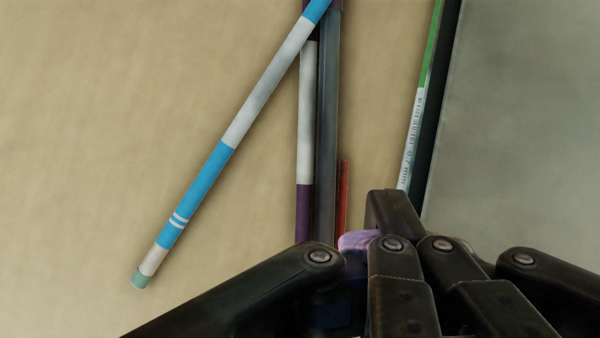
### Where does the small red rod sit laterally compared with the fingertips? Tell me briefly.
Probably 0.010 meters to the left.

### Which way and how far, horizontally and vertically, to line the fingers up with the dark pen seen at <329, 125>? Answer in a sentence.
Move 0.016 meters to the left and 0.017 meters up to align with the dark pen seen at <329, 125>.

### How far are the fingers' ends from the purple white pencil seen at <306, 194>? Answer in a sentence.
I'd put it at 0.049 meters.

### wrist view, how much up or down to line the jaws with the spot at pixel <529, 54>? Tell me briefly.
Just 0.045 meters up.

### How far apart are the fingertips and the spot at pixel <191, 230>? Tell me briefly.
0.088 meters away.

### left or right to line up w/ the spot at pixel <24, 85>? Tell me briefly.
Easy: left.

### How much does the wrist need to advance for the fingertips to be even with the small red rod? Tell me briefly.
Close to 0.041 meters.

